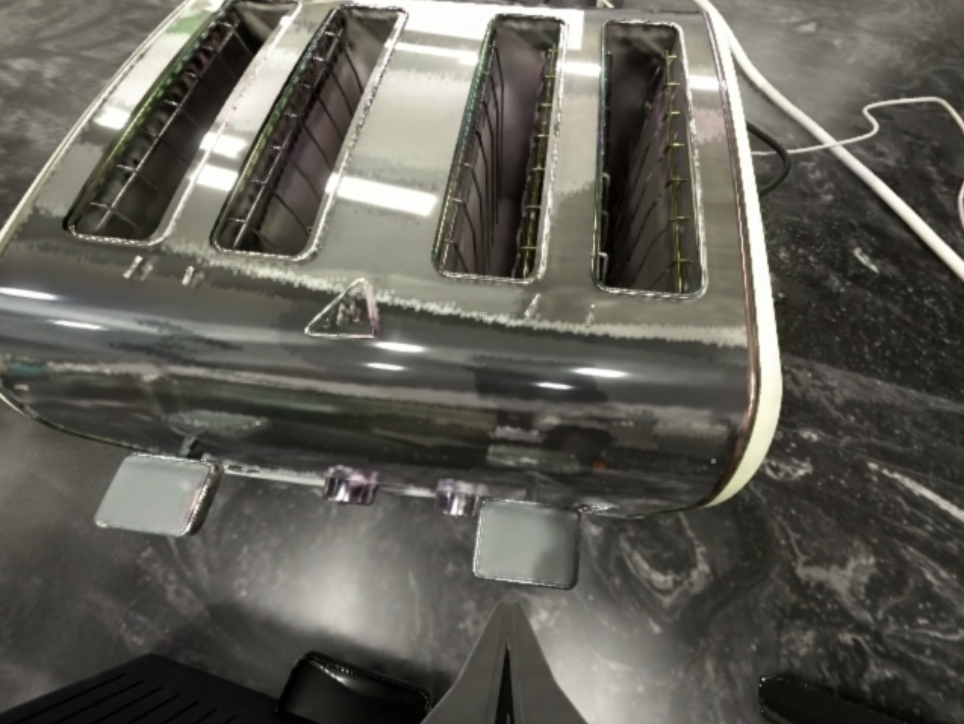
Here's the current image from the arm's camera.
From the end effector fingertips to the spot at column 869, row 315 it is 34.9 centimetres.
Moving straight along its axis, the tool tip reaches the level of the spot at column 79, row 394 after 5.0 centimetres.
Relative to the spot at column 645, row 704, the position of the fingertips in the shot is higher.
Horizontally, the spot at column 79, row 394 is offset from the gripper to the left.
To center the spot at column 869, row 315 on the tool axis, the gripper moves 26.9 centimetres to the right and 2.0 centimetres down.
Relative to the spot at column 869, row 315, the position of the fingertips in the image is lower.
